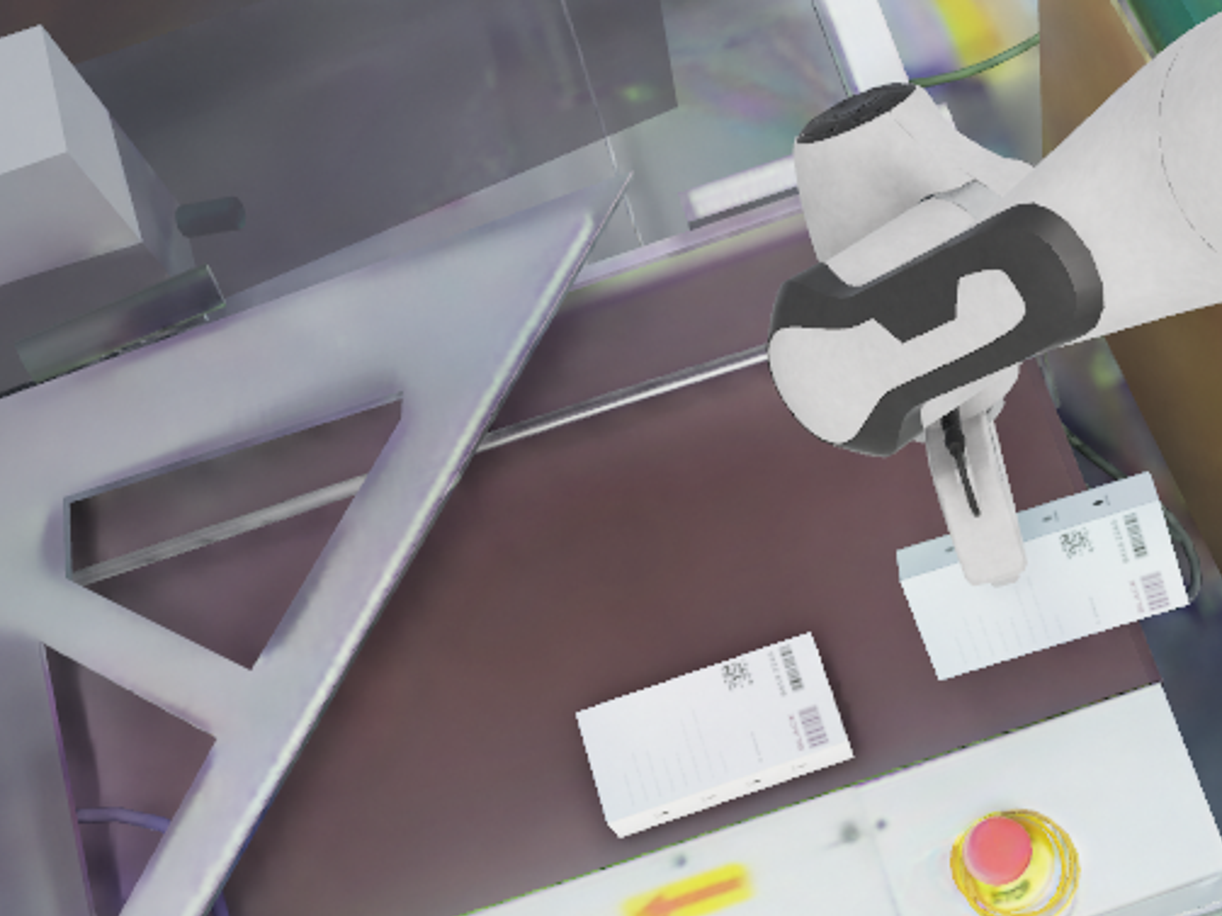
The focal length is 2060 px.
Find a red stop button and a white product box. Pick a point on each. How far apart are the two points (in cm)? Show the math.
Red stop button: at (994, 849), depth ≈ 128.1 cm
White product box: at (1109, 540), depth ≈ 123.2 cm
Difference in the image plane ≈ 19.9 cm
Depth difference = 128.1 − 123.2 = 4.9 cm
Distance = √(difference in the image plane² + depth difference²) = √(19.9² + 4.9²) = 20.5 cm
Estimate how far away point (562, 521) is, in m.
1.42
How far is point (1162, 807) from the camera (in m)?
1.31
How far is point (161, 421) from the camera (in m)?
1.41
